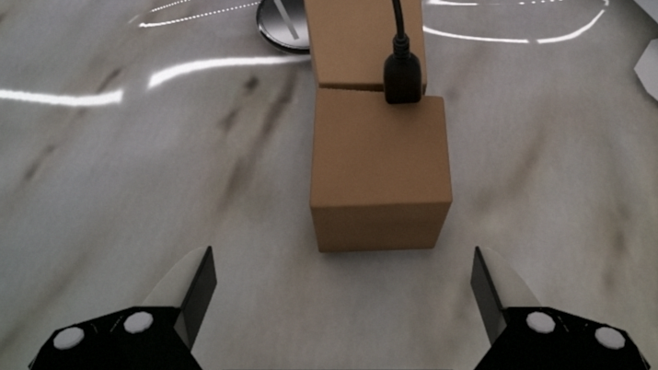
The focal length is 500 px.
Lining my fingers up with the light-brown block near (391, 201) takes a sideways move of 18 mm to the right.
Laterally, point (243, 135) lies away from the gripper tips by 57 mm to the left.
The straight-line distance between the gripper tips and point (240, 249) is 78 mm.
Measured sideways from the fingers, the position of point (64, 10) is 183 mm to the left.
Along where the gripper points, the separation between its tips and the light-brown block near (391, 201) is 16 mm.
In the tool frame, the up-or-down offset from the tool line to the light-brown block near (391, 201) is 9 mm up.
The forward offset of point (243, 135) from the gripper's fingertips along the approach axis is 102 mm.
